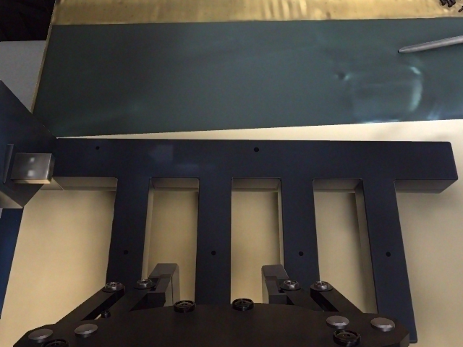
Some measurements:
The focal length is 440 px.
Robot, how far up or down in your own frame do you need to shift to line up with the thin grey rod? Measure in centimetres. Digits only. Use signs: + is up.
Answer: 11.4
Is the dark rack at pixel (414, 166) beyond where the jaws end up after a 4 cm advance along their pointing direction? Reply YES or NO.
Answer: YES
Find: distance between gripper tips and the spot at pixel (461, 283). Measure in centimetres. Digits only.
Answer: 12.5
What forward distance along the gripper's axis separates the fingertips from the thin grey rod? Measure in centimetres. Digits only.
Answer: 12.3
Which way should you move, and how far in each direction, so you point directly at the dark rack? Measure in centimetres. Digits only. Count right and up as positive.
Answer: [9.7, 4.2]
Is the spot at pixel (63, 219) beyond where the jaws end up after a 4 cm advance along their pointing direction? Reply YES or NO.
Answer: YES
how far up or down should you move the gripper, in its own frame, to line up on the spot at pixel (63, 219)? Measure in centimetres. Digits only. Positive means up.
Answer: 1.4
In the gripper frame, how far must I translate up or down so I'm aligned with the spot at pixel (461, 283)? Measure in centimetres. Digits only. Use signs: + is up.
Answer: -1.4
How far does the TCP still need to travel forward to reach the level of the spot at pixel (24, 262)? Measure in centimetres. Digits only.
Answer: 4.6
